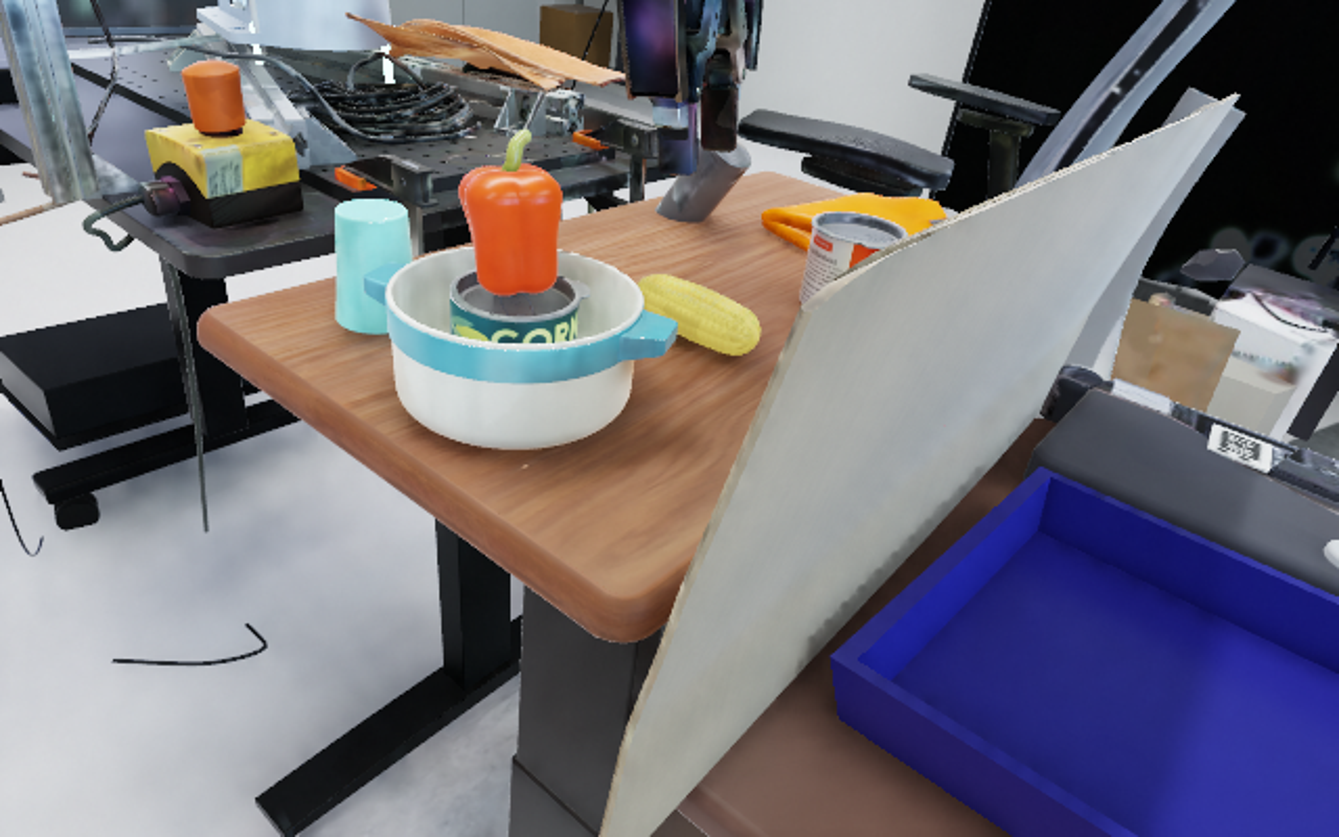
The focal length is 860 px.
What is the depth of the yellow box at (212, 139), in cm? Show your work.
True size ≈ 11.2 cm
Edge pixels: (201, 60), (225, 225)
Apparent size = √((225 − 201)² + (225 − 60)²) = 167 px
Depth = focal length × true size / apparent size = 860 × 11.2 / 167 = 57.7 cm
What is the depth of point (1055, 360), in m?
0.694
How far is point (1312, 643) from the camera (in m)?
0.522
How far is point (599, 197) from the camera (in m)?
0.891
